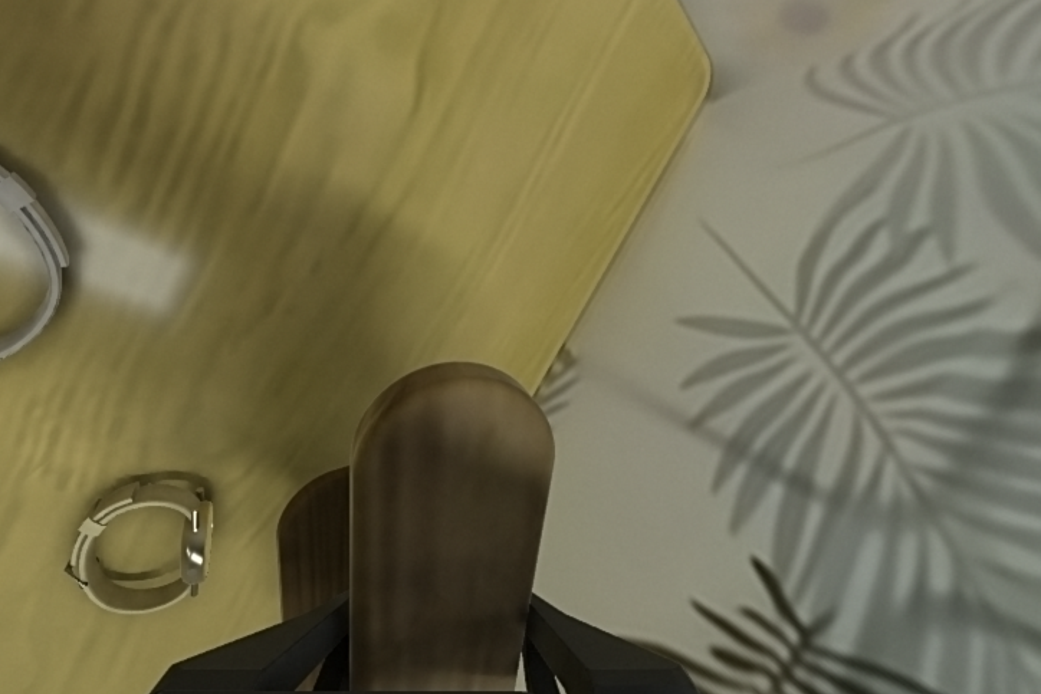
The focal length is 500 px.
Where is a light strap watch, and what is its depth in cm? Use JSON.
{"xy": [190, 563], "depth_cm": 19.0}
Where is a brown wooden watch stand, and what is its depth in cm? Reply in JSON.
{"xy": [462, 579], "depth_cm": 12.9}
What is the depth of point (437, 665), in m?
0.14
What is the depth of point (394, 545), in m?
0.12
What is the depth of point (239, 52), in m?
0.17
